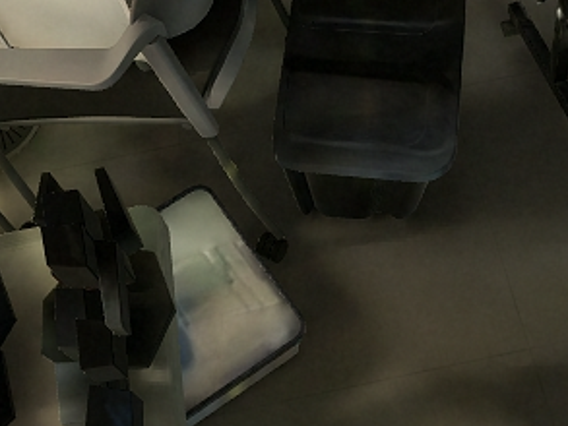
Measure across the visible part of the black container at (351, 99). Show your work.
Actual size ≈ 33.2 cm
Edge pixels: (285, 51), (463, 64)
Size in the image = sqrt((463 - 285)^2 + (64 - 51)^2) = 178 px
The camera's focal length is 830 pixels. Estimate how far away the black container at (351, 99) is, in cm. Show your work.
Depth = focal length * actual size / size in the image = 830 * 33.2 / 178 = 154.8 cm
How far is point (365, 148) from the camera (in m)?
1.442
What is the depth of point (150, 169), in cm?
180.5
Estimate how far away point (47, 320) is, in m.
0.976
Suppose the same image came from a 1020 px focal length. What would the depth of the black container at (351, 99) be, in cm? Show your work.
Depth = focal length * actual size / size in the image = 1020 * 33.2 / 178 = 190.2 cm
